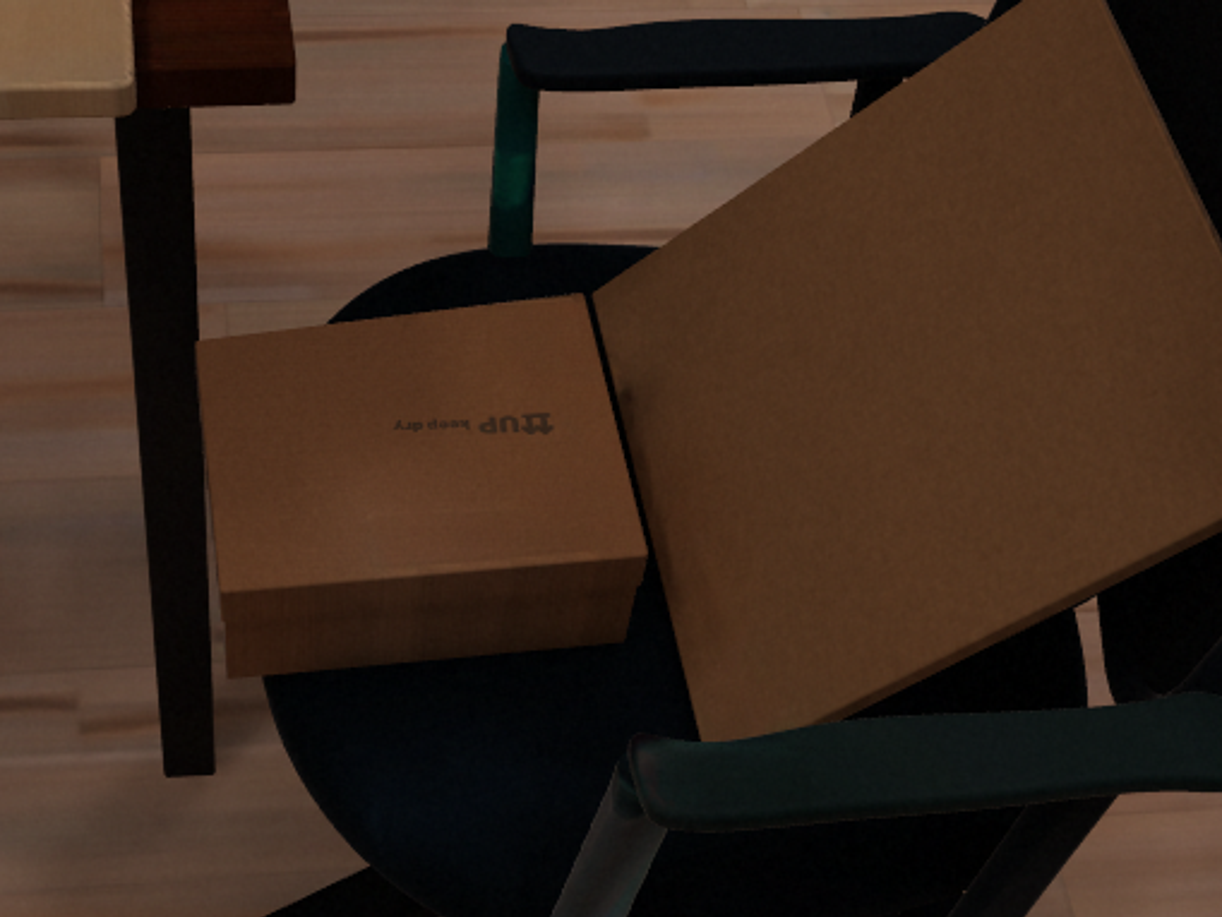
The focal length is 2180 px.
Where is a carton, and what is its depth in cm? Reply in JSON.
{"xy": [378, 445], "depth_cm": 117.3}
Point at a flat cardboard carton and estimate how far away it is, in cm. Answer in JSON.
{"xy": [1019, 382], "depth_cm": 109.9}
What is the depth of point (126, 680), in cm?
172.8
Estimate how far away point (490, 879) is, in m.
1.127
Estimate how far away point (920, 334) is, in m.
1.156
